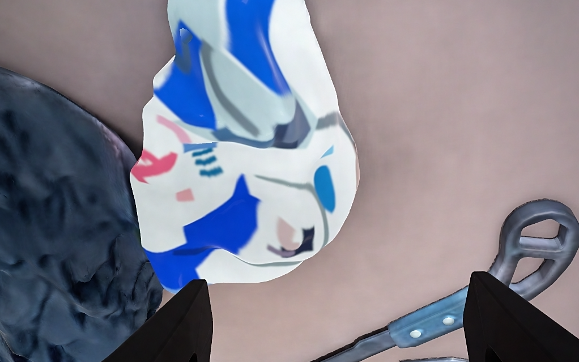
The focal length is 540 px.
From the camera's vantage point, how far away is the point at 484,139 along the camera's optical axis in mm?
231

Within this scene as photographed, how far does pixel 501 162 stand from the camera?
237 millimetres

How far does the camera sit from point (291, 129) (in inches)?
6.91

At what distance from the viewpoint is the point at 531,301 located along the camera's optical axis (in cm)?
28.7

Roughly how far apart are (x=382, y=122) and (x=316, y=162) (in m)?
0.045

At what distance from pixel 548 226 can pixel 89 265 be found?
21.4 cm

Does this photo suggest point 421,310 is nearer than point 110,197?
No

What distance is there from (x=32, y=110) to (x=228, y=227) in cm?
9.5

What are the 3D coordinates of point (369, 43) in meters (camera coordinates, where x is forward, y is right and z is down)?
(0.210, 0.031, -0.053)

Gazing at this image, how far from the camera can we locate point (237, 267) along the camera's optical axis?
0.222 metres

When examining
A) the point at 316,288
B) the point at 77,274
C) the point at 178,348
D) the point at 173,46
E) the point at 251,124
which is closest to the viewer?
the point at 178,348

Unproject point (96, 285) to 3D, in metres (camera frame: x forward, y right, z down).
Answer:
(0.247, -0.088, 0.048)

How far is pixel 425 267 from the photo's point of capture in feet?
0.911

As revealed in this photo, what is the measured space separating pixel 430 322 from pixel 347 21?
0.172 meters

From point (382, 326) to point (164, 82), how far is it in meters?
0.200

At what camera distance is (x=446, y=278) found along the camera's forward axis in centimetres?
28.1

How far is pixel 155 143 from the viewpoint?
0.618ft

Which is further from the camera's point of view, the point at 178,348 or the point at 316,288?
the point at 316,288

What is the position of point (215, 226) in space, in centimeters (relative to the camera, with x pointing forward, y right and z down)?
(20.8, -2.9, 1.8)

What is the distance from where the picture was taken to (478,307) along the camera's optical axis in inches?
3.95

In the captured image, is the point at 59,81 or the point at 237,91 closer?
the point at 237,91

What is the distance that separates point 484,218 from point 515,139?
4.5 centimetres

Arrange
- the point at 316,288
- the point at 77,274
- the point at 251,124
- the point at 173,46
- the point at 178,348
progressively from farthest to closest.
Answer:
the point at 316,288 > the point at 77,274 > the point at 173,46 > the point at 251,124 > the point at 178,348
